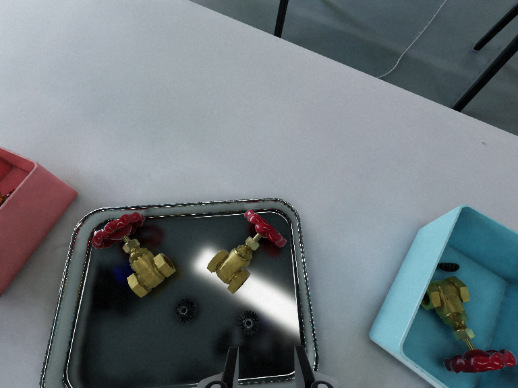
Can you confirm the jaws are lined up with the black gear @ 180,310 to within 4 centimetres?
Answer:
No
how far the spot at pixel 470,247 from gripper fingers
(Unit: centimetres)
Answer:
23.2
Along the approach direction, how far must the gripper still advance to reach the brass valve @ 138,259? (Unit: centimetres)
Answer:
6.3
How far do I shift left or right to line up with the brass valve @ 138,259? (Unit: centimetres) Count right as positive.
Answer:
-11.8
left/right distance from the fingertips to the spot at pixel 164,349
(Unit: centimetres) Positive means right.
Answer:
-9.1
How far away from the viewer does the black gear @ 180,310 sit? (Unit: centimetres)
Answer:
22.8
